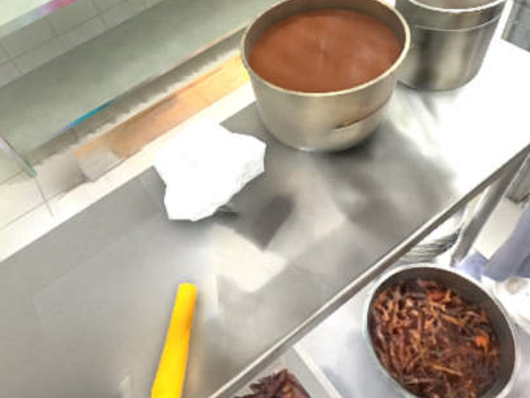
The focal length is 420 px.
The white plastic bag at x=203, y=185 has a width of four inches.
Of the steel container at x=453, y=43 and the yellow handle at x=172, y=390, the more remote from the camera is the steel container.
